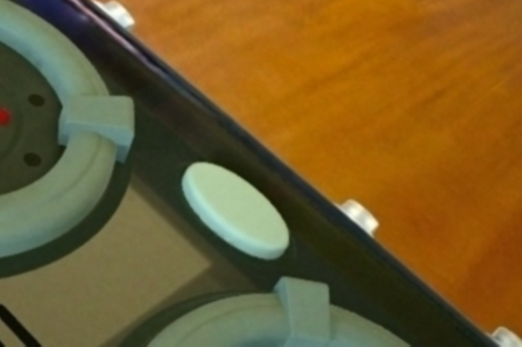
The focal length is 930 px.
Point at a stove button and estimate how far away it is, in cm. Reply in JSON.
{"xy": [227, 212], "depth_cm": 20.7}
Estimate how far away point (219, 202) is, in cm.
20.9
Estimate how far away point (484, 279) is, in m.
0.28
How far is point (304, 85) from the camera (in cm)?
33.1
